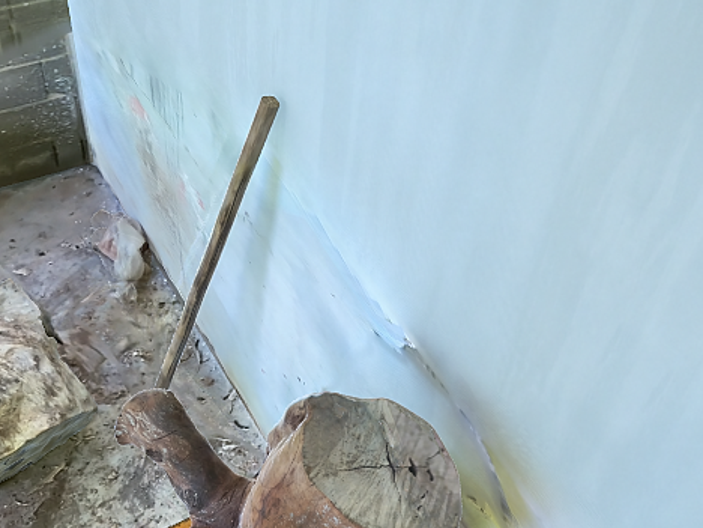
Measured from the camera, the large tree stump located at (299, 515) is 4.7 ft away.
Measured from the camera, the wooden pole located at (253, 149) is 6.4 ft away.
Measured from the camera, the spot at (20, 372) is 8.4 ft away.
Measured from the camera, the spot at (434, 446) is 4.9 ft away.
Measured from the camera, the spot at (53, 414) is 8.4 ft away.
